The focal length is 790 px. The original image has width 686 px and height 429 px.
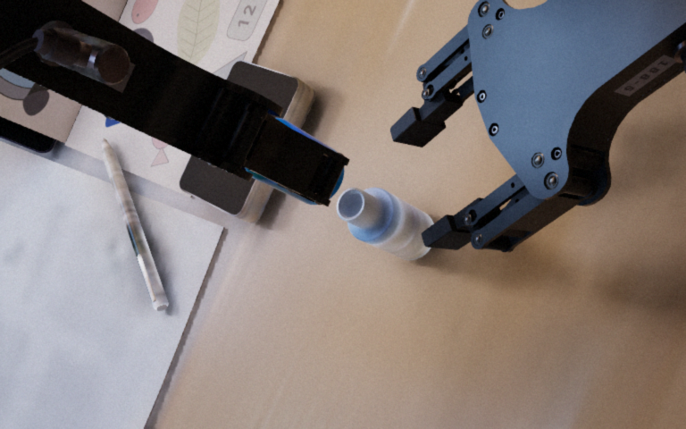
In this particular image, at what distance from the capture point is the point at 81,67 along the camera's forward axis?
19.0 centimetres

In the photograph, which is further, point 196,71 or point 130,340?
point 130,340

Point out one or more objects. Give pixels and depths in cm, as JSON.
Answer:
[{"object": "pen", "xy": [124, 198], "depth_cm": 51.8}, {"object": "small bottle", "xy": [369, 220], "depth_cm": 35.6}, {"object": "black stand", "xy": [25, 133], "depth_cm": 58.4}]

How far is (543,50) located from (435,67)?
0.061 metres

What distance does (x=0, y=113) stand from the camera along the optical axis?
575 millimetres

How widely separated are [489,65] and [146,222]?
28.5cm

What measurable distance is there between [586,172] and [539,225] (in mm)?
27

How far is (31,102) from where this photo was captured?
580 mm

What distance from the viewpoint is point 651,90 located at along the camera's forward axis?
27.5cm

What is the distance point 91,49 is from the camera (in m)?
0.187

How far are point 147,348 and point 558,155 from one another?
0.302 metres

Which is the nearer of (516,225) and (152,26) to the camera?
(516,225)

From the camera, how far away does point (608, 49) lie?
0.264 metres

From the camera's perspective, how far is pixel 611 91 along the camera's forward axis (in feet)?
0.885

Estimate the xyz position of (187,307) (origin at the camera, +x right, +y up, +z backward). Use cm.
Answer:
(-9.4, -5.6, -47.3)

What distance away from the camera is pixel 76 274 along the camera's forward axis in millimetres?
538

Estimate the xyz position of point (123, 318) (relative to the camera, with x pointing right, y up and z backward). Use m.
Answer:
(-0.140, -0.066, -0.501)

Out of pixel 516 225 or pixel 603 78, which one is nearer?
pixel 603 78
